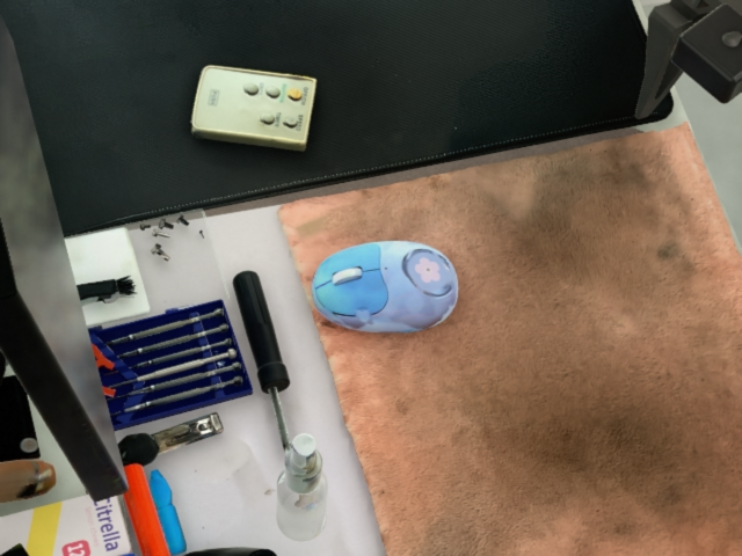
the light blue mouse @ column 416, row 275 how wide
A. 0.01 meters B. 0.03 meters C. 0.06 meters
C.
longest dimension the light blue mouse @ column 416, row 275
A. 0.09 meters B. 0.16 meters
A.
How far into the scene is the light blue mouse @ column 416, row 275, counting from the camera?
A. 0.29 meters B. 1.27 meters C. 0.14 meters D. 0.60 meters
B.
